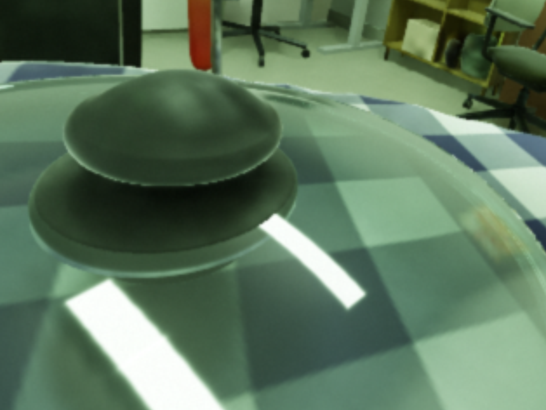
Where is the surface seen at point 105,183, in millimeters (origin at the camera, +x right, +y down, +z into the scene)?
(-35, -8, 117)

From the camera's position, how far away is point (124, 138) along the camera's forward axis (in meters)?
0.103

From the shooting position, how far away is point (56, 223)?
11.3 centimetres

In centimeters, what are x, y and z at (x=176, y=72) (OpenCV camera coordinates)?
(-2.2, -3.5, 11.3)

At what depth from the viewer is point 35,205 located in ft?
0.387

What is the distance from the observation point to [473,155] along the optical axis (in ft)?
0.705

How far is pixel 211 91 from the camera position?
109 mm

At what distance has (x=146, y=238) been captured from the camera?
0.108 metres

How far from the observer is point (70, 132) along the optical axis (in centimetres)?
10.8

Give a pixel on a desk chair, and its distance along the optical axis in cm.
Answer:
(513,19), 135.8 cm

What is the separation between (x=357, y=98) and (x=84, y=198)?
184mm

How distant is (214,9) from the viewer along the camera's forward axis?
303mm
